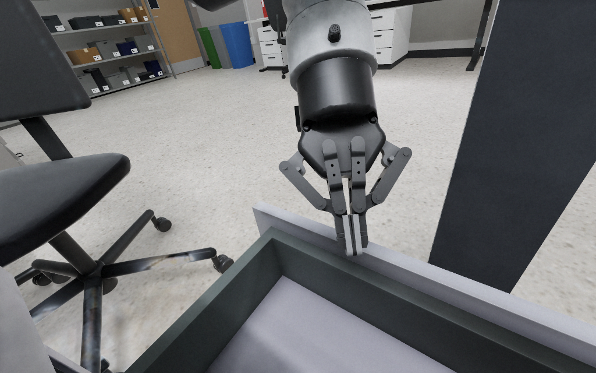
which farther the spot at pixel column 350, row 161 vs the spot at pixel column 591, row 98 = spot at pixel column 591, row 98
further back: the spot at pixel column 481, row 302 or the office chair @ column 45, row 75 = office chair @ column 45, row 75
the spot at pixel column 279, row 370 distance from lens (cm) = 29.6
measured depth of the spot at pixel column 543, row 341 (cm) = 21.0
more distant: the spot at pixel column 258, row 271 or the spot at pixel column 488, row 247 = spot at pixel column 488, row 247
